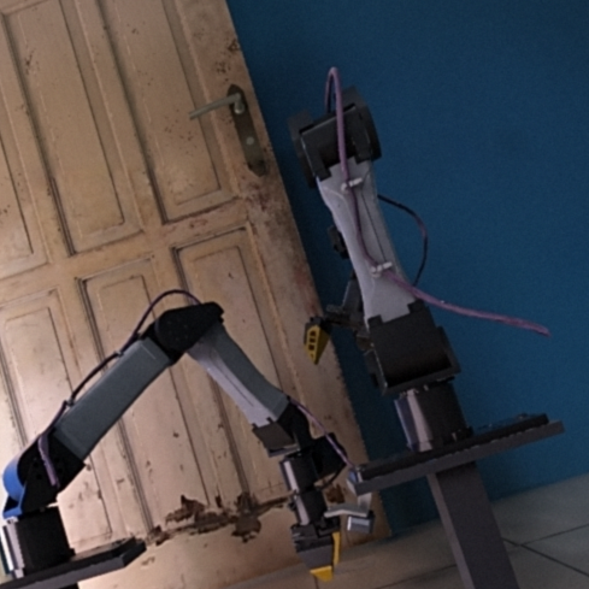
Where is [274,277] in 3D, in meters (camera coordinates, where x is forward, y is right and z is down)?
(1.107, -0.046, -0.026)

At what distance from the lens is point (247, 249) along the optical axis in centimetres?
113.5

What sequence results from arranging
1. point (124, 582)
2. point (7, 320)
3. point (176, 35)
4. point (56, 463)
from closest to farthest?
point (56, 463) → point (124, 582) → point (7, 320) → point (176, 35)

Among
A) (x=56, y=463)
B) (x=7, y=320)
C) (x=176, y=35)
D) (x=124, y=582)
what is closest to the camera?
(x=56, y=463)

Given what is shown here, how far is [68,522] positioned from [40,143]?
33.23 inches

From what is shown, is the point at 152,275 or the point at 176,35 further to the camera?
the point at 176,35

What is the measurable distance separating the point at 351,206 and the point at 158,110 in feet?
2.491

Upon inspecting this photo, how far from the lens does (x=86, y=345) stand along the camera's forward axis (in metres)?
1.071

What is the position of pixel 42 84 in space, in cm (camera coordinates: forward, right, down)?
(123.0, -57.0, -45.3)

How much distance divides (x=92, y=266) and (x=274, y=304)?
408mm

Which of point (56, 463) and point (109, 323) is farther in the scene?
point (109, 323)

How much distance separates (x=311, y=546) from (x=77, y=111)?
105.6 centimetres

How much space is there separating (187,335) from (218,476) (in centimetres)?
43.0

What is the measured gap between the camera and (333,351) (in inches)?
41.97

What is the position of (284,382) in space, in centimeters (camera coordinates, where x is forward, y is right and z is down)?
(106.1, -2.1, 19.1)

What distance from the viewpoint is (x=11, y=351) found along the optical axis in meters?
1.081

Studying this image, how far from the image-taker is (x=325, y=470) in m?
0.817

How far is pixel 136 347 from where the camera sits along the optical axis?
2.208ft

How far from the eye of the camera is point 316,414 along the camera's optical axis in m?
1.032

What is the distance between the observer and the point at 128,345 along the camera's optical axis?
0.691 metres

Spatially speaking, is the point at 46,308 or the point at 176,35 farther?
the point at 176,35

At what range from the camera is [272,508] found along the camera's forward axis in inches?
38.60

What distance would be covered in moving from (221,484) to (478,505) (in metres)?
0.634
